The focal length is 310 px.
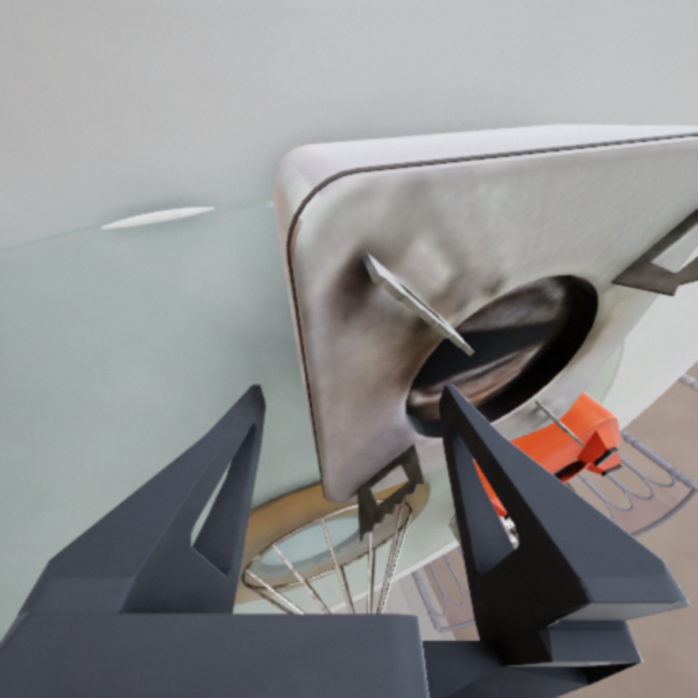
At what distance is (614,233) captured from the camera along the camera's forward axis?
10.4cm

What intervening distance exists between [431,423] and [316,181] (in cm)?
13.6

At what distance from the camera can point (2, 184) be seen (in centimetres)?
11.4

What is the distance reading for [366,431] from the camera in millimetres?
132

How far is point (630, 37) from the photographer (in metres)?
0.158

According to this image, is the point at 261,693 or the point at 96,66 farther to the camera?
the point at 96,66

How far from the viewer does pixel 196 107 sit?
11.8 centimetres

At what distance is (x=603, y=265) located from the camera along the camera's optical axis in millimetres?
113

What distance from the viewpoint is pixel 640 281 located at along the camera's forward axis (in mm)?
116

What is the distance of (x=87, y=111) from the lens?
10.9 centimetres

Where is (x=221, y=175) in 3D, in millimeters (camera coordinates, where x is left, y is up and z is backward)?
(55, 75, -135)

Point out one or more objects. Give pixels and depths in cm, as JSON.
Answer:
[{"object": "grey stove", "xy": [378, 307], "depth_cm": 8.9}, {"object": "grey chair", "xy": [642, 509], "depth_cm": 94.2}]

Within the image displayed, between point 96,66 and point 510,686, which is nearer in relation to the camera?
point 510,686

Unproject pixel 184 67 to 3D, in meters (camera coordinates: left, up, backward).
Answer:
(0.058, 0.099, -0.111)

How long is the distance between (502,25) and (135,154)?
16.3 centimetres

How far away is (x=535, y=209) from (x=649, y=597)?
0.287 feet

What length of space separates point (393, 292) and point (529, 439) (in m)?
0.329

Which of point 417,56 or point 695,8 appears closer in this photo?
point 417,56
